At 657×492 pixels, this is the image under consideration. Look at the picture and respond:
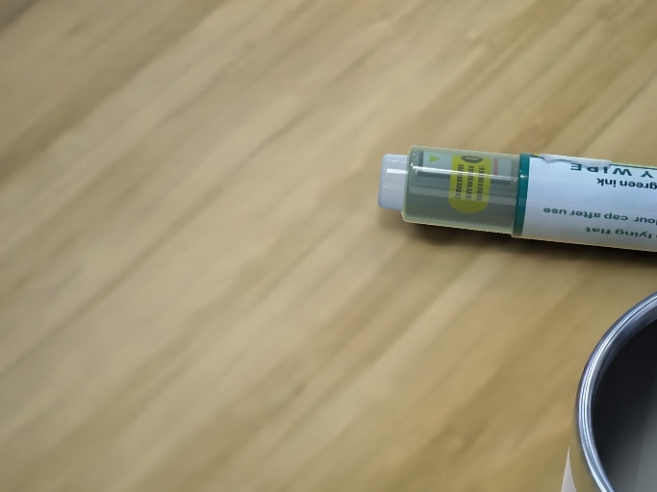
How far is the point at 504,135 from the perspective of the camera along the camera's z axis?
0.740 m

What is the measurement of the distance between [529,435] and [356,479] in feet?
0.133

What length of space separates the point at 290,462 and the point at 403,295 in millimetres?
60

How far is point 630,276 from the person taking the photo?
705 mm

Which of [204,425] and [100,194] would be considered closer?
[204,425]

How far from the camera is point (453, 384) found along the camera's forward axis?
2.210 ft

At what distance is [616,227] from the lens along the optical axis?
699 millimetres

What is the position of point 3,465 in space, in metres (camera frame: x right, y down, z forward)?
(-0.068, 0.046, 0.646)

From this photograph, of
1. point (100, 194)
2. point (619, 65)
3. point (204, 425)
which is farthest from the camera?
point (619, 65)

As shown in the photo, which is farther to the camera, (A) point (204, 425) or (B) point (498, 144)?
(B) point (498, 144)

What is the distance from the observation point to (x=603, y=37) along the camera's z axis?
2.532 ft

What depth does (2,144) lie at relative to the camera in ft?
2.375

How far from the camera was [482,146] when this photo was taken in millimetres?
736

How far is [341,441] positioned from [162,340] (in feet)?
0.160

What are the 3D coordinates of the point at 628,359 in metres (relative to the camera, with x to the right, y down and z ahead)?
(0.053, 0.020, 0.542)

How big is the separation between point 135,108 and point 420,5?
8.4cm

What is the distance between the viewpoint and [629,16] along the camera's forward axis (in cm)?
77.9
